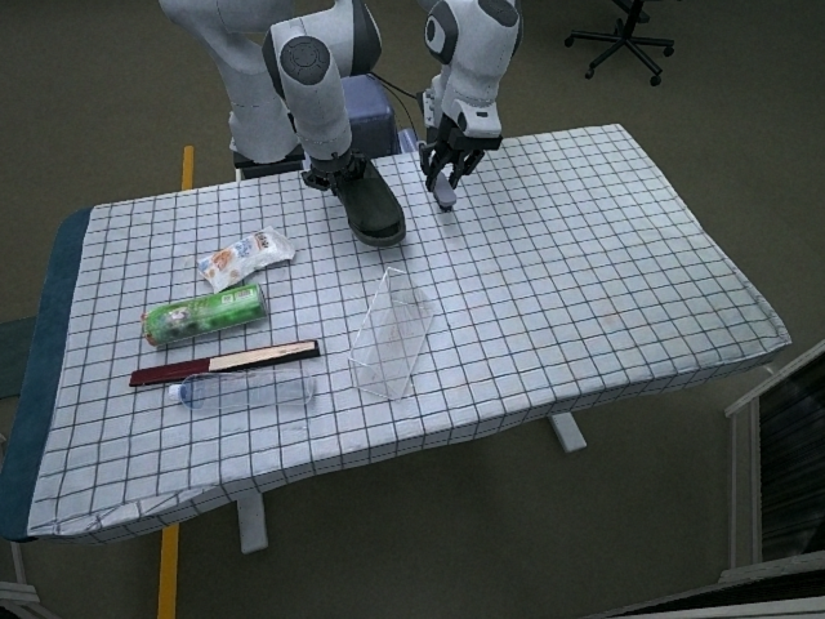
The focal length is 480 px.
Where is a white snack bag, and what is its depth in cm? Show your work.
Location: (254, 249)
Edges: (204, 277), (287, 239)
Size in the image = sqrt((287 - 204)**2 + (277 - 239)**2) = 91 px
Real size ~ 17.9 cm
Distance = focal length * real size / size in the image = 480 * 17.9 / 91 = 94.4 cm
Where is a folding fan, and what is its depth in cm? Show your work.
Location: (233, 357)
Edges: (130, 380), (319, 346)
Size in the image = sqrt((319 - 130)**2 + (380 - 346)**2) = 192 px
Real size ~ 33.1 cm
Distance = focal length * real size / size in the image = 480 * 33.1 / 192 = 82.8 cm
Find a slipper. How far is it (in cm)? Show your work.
Location: (362, 201)
Edges: (351, 180), (393, 244)
Size in the image = sqrt((393 - 351)**2 + (244 - 180)**2) = 77 px
Real size ~ 15.6 cm
Distance = focal length * real size / size in the image = 480 * 15.6 / 77 = 97.2 cm
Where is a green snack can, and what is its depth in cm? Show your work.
Location: (226, 312)
Edges: (196, 298), (206, 334)
Size in the image = sqrt((206 - 196)**2 + (334 - 298)**2) = 37 px
Real size ~ 6.7 cm
Distance = focal length * real size / size in the image = 480 * 6.7 / 37 = 86.9 cm
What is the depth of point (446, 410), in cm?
81.7
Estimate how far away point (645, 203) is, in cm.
111.2
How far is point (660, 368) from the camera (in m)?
0.87
